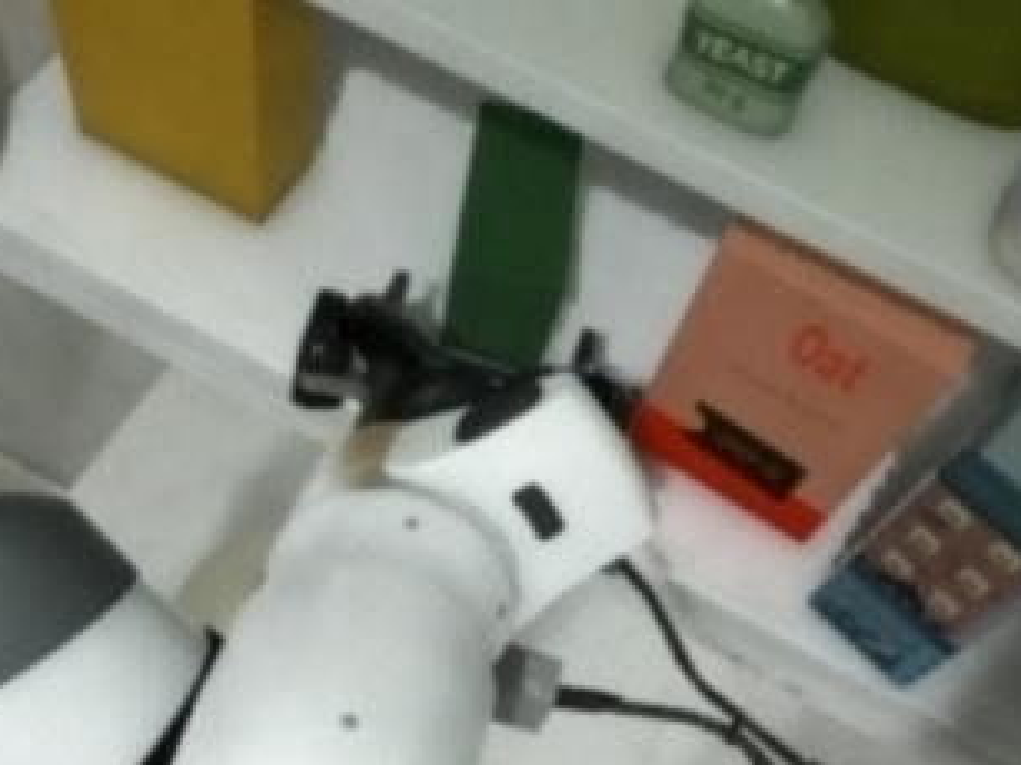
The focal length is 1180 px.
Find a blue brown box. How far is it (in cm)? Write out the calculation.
Pixel: (896, 597)
Edges: (886, 515), (998, 628)
Span in the image = √((998 - 886)² + (628 - 515)²) = 159 px
Real span ≈ 7.1 cm
Distance = focal length × real span / span in the image = 1180 × 7.1 / 159 = 52.7 cm
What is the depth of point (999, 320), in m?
0.424
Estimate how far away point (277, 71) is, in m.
0.619
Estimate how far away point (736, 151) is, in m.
0.431
